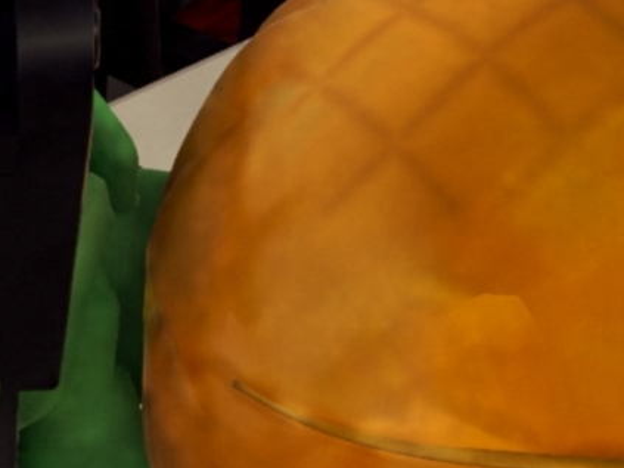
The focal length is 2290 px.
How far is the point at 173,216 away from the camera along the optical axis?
245 mm

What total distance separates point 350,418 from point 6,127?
6.7 centimetres

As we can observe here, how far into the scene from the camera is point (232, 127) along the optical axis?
24.4 centimetres

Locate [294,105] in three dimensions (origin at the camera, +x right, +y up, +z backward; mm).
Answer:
(-2, 13, -238)

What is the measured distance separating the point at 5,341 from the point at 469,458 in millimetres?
49

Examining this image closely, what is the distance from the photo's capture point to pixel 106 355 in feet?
0.866

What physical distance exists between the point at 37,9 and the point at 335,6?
86 millimetres

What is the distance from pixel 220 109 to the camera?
0.813 ft

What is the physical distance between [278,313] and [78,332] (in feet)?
0.138

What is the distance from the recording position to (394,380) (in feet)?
0.731

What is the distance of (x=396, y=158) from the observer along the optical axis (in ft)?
0.749

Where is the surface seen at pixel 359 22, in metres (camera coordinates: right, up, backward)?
(0.005, 0.022, -0.243)

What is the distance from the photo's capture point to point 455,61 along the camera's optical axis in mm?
233

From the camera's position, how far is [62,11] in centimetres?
16.6

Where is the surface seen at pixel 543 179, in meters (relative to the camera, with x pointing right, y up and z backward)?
(0.022, 0.005, -0.224)

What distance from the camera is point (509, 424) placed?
22.2cm

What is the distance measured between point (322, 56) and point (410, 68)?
0.011 metres
